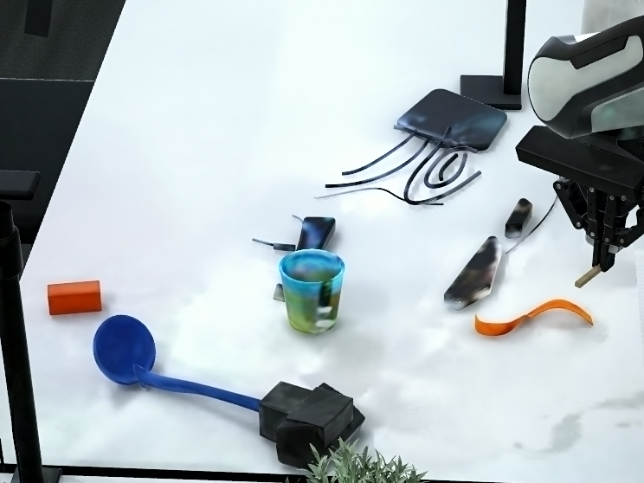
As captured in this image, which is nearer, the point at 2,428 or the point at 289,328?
the point at 2,428

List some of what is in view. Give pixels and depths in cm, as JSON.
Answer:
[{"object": "potted plant", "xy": [346, 466], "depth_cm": 163.9}, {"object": "cup", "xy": [313, 293], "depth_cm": 202.7}, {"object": "small black block", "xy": [511, 224], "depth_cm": 222.2}, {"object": "blue ladle", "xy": [132, 344], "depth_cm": 201.3}]

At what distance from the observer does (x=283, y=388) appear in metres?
1.908

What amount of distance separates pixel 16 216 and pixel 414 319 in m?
0.860

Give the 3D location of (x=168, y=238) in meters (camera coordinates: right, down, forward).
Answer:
(-0.189, -0.004, 2.241)

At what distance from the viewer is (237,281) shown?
2160 millimetres

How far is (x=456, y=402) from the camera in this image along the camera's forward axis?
1.959 meters

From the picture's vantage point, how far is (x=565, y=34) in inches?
106.71

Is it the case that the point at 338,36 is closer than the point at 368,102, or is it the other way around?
the point at 368,102

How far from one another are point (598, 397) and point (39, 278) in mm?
679

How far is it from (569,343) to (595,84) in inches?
18.39

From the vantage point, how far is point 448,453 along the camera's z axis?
1.887m

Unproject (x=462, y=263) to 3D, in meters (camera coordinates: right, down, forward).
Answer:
(0.169, 0.027, 2.189)

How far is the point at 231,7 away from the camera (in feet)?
9.181

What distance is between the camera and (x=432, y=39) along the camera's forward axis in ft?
8.857

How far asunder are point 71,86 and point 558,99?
1.506 meters

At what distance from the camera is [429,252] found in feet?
7.251

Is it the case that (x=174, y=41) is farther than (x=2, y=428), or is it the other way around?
(x=174, y=41)
